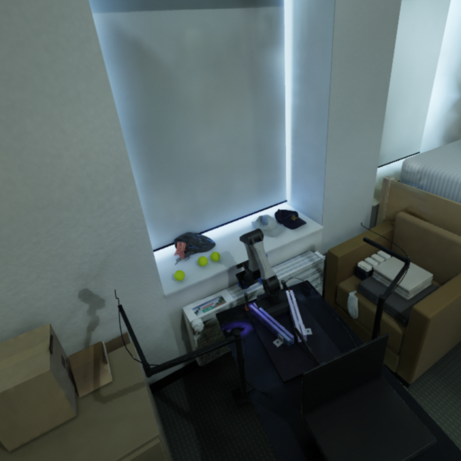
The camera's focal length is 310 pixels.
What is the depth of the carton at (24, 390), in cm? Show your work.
Physical size ≈ 42.7 cm
Edges: (0, 342), (45, 432)
Apparent size = sqrt((45 - 0)^2 + (432 - 342)^2) = 101 px
Distance from the camera = focal length * physical size / apparent size = 310 * 42.7 / 101 = 131.1 cm
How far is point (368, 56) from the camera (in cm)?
189.3
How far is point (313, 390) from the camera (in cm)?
106.0
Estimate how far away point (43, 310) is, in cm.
148.3
